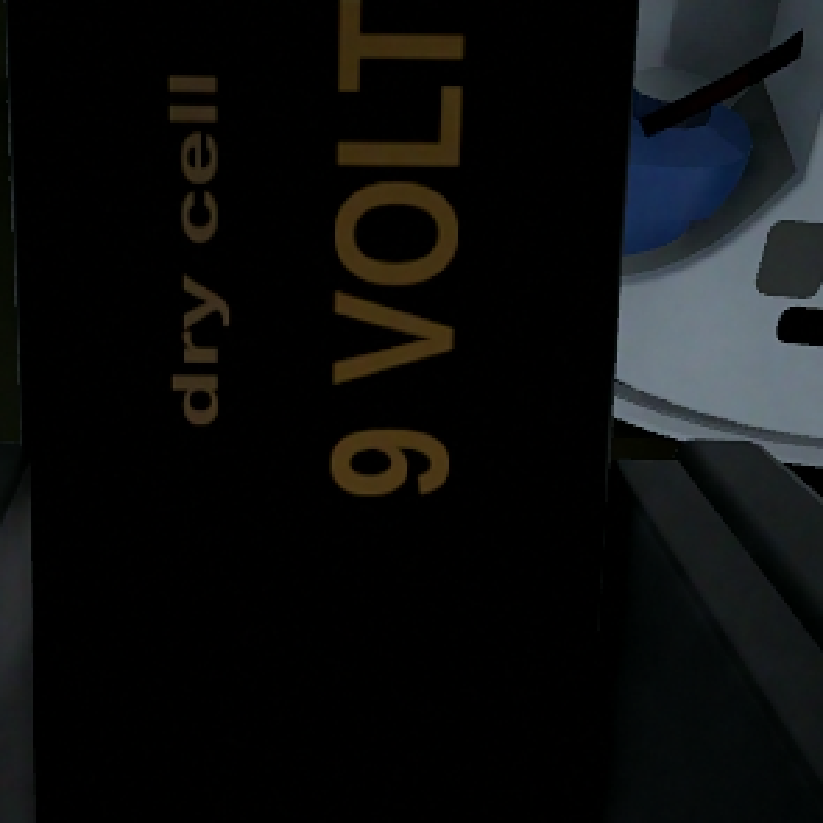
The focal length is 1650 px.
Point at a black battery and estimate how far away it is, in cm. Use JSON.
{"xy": [422, 230], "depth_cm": 6.7}
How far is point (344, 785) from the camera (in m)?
0.074
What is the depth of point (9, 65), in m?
0.066
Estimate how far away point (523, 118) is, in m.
0.066
